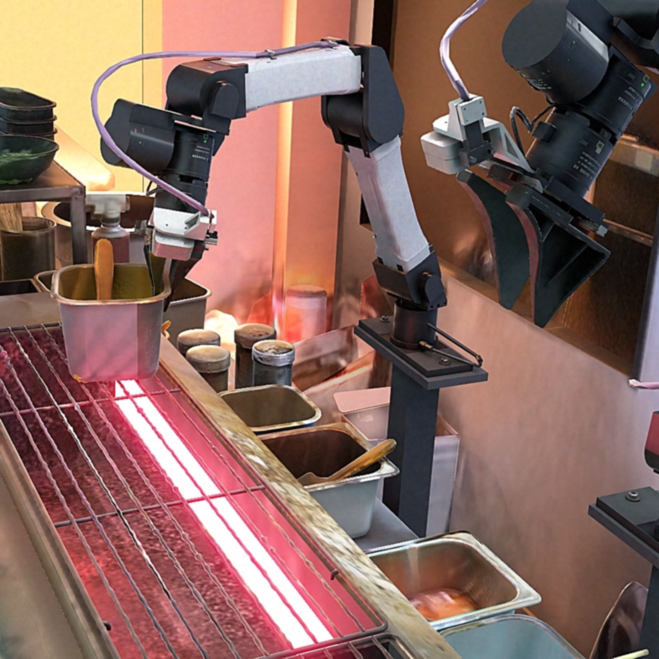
Q: Distance from the metal grate located at (289,573) to point (219,594), in metres? Answer in JSON.
A: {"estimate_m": 0.36}
Q: Report the depth value at the metal grate located at (289,573). (in metres) Answer in JSON.
A: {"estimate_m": 0.99}
Q: What is the distance between the camera and point (377,575), in metres? Answer in JSON.
A: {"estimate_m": 1.08}
Q: ok so point (316,324) and point (100,357), which one is further away from the camera in this shot
Answer in JSON.
A: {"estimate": "point (316,324)"}
Q: From where this photo was taken, how far away is point (145,160), in metres? Answer in JSON.
A: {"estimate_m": 1.26}
Q: Tell me the distance from the viewpoint to point (170,55). (in metres) Answer in JSON.
A: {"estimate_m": 1.32}
Q: Point (219,594): less than 3 m from camera? Answer in JSON.
A: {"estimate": true}
